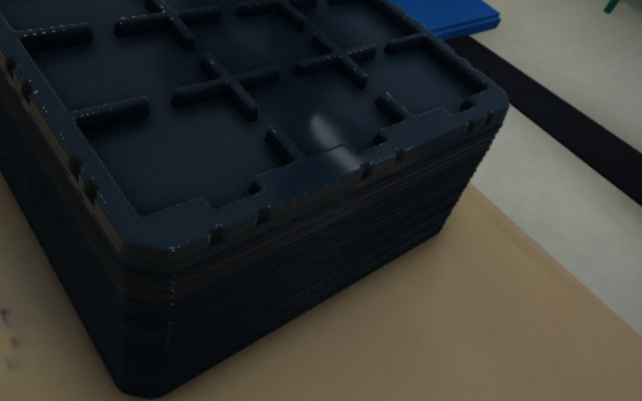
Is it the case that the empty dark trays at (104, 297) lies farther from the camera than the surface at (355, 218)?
nope

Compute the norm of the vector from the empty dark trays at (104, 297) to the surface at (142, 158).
roughly 8.4 cm

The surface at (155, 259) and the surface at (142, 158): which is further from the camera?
the surface at (142, 158)

